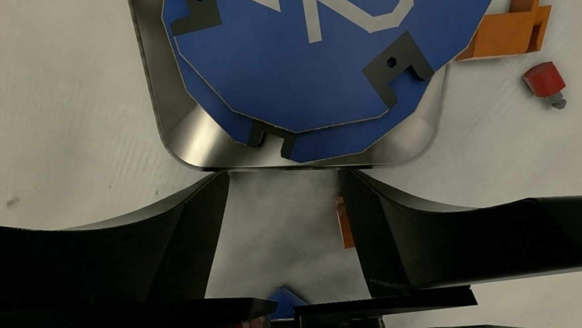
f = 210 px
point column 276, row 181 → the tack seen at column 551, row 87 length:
177 mm
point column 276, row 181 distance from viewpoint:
159 mm
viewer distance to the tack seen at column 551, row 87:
118 mm
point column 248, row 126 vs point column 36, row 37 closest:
point column 248, row 126
